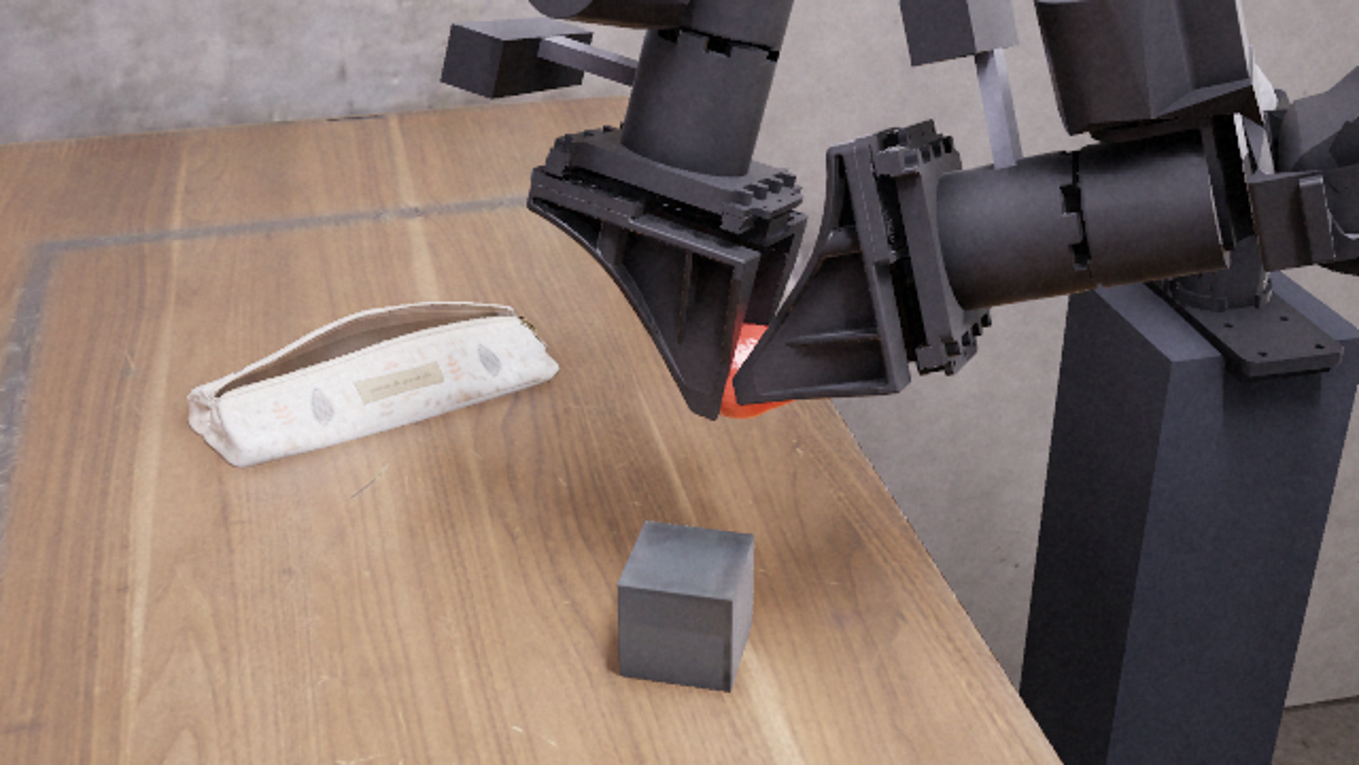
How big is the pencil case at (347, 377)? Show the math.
Real size ≈ 21.2 cm
Opposite edges: (189, 423), (532, 325)
Size in the image = √((532 - 189)² + (423 - 325)²) = 357 px
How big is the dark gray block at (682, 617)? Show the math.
Real size ≈ 7.3 cm
Opposite edges: (674, 684), (694, 527)
Size in the image = √((694 - 674)² + (684 - 527)²) = 158 px
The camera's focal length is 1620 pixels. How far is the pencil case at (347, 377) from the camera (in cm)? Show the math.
Distance from the camera = focal length × real size / size in the image = 1620 × 21.2 / 357 = 96.2 cm
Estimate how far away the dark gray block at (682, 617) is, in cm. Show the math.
Distance from the camera = focal length × real size / size in the image = 1620 × 7.3 / 158 = 74.8 cm
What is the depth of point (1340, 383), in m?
1.056
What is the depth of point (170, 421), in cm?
94.8
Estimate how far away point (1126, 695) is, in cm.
114.5
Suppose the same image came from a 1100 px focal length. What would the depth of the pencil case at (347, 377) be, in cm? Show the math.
Distance from the camera = focal length × real size / size in the image = 1100 × 21.2 / 357 = 65.3 cm
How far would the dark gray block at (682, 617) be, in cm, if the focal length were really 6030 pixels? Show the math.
Distance from the camera = focal length × real size / size in the image = 6030 × 7.3 / 158 = 278.6 cm
